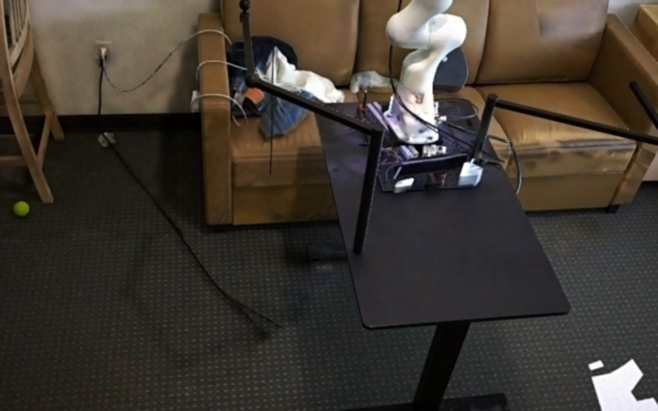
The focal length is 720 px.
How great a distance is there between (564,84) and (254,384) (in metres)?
2.06

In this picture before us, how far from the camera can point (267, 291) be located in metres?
2.95

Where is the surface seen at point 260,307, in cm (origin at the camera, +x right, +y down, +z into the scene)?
(-27.3, 41.0, 289.2)

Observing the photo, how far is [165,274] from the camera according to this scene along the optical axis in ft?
9.75

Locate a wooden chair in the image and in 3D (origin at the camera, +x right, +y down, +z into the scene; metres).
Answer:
[11,84], at (-1.215, -0.464, 2.764)

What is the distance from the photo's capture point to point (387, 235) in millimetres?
2191

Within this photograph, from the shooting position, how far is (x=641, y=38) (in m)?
3.48

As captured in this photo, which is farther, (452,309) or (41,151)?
(41,151)

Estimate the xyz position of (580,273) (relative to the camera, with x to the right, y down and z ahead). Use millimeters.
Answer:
(1106, 300, 3178)

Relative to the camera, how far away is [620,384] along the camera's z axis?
9.114 feet

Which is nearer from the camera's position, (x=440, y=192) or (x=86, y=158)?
(x=440, y=192)

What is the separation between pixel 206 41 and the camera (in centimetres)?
297.6

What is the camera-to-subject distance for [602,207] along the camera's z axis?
3.51 metres

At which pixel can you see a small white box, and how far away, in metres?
[466,175], 2.345 metres

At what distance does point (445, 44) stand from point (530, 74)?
131.0 centimetres

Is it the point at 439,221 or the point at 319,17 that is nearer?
the point at 439,221

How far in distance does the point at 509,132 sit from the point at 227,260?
1325 millimetres

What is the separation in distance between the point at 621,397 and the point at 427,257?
1.16m

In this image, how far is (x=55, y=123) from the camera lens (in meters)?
3.44
